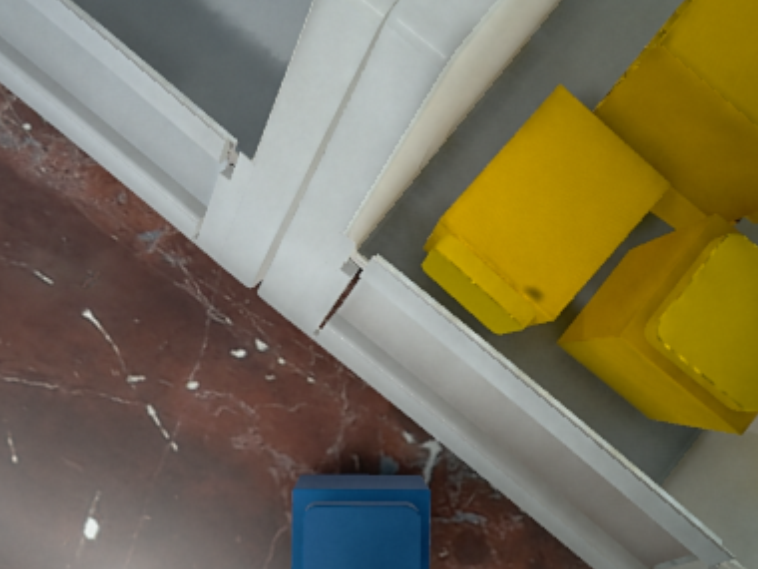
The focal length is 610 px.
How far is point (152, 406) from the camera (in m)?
0.160
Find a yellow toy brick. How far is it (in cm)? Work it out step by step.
Position in the image: (517, 278)
Opposite edges: (464, 305), (616, 134)
Apparent span = sqrt((616 - 464)**2 + (305 - 134)**2) = 229 px
Physical span ~ 4.8 cm
Distance from the camera = focal length * physical span / apparent span = 610 * 4.8 / 229 = 12.8 cm
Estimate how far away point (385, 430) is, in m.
0.162
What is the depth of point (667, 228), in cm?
16.2
